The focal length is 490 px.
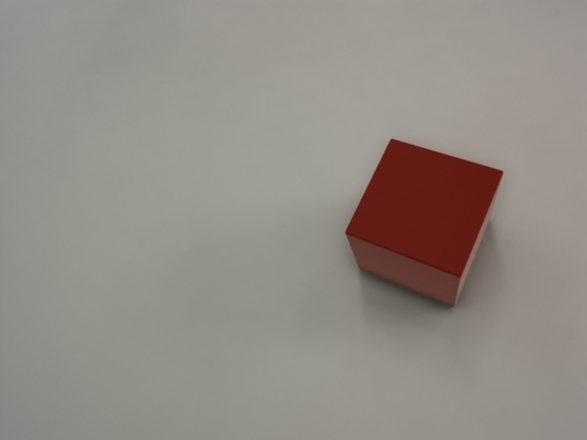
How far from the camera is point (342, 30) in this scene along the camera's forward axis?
0.994 ft

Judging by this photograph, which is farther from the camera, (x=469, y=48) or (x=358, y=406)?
(x=469, y=48)

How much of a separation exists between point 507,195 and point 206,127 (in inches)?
6.83

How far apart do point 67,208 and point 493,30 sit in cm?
27.0

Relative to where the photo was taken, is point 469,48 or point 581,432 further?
point 469,48

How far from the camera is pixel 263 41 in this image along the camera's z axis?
0.316 m

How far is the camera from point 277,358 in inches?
9.06

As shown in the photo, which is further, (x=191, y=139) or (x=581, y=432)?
(x=191, y=139)

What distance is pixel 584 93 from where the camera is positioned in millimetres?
247

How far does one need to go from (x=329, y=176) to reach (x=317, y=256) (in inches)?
1.80

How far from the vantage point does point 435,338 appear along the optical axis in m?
0.217

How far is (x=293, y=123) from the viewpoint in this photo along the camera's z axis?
283mm

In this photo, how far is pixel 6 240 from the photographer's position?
300mm

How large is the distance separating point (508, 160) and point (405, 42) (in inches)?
3.80

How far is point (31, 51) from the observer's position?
37.0 centimetres

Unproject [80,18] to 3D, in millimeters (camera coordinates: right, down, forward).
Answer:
(-161, -153, 371)

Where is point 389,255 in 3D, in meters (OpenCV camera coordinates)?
(0.038, 0.014, 0.196)
